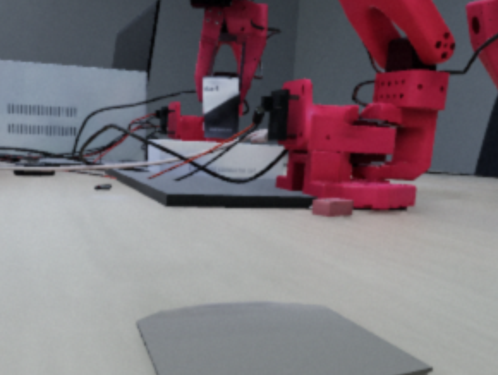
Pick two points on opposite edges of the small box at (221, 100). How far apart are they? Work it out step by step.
Physical size ≈ 6.3 cm
Edge pixels: (221, 75), (221, 139)
Size in pixels = 139 - 75 = 64 px
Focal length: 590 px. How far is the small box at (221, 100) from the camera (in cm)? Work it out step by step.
Distance from the camera = focal length × physical size / size in pixels = 590 × 6.3 / 64 = 58.1 cm
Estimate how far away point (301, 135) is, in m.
0.44
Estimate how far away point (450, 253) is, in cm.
27.6
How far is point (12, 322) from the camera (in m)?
0.15
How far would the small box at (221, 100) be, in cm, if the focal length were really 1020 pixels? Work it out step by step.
Distance from the camera = focal length × physical size / size in pixels = 1020 × 6.3 / 64 = 100.4 cm
